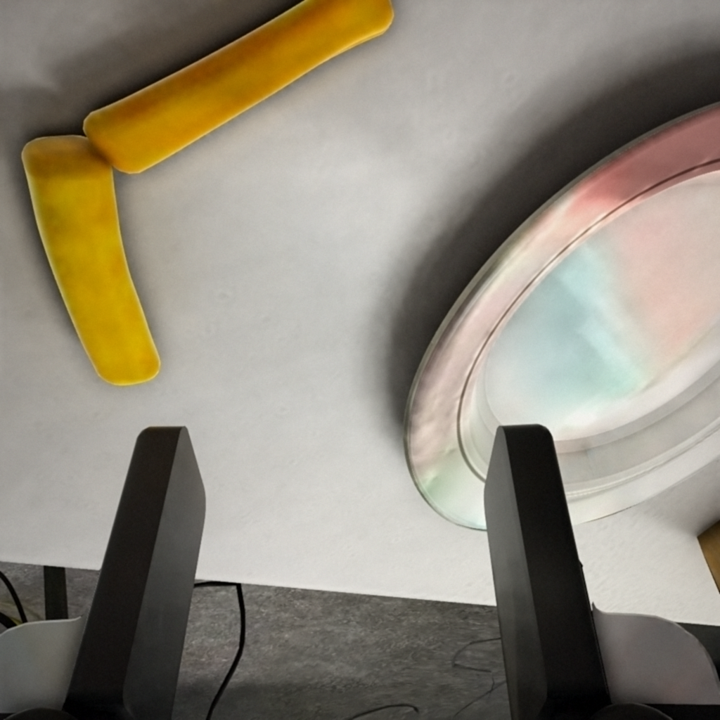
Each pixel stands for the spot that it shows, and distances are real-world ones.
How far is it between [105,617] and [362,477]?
14.7 cm

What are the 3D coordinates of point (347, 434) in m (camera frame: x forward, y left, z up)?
(0.206, 0.004, -0.022)

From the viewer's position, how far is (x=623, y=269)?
195mm

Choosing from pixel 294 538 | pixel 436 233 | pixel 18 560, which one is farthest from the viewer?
pixel 294 538

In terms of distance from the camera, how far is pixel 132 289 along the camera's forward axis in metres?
0.14

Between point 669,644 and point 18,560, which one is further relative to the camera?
point 18,560

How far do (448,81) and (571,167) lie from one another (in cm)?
4.3

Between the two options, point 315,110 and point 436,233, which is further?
point 436,233

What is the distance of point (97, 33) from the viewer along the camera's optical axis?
116 mm

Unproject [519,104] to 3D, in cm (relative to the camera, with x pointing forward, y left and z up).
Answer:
(15.2, -3.4, 5.5)

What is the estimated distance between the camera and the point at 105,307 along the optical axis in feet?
0.44

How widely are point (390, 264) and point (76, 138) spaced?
7.5 cm

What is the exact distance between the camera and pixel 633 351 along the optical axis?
0.22 meters

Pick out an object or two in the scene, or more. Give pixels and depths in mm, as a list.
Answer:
- yellow fry (79,210): 120 mm

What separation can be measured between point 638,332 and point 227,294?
0.422 feet

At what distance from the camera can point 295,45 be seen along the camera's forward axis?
0.383 feet

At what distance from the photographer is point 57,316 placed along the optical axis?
14.8cm

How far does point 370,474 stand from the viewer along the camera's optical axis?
0.730 ft
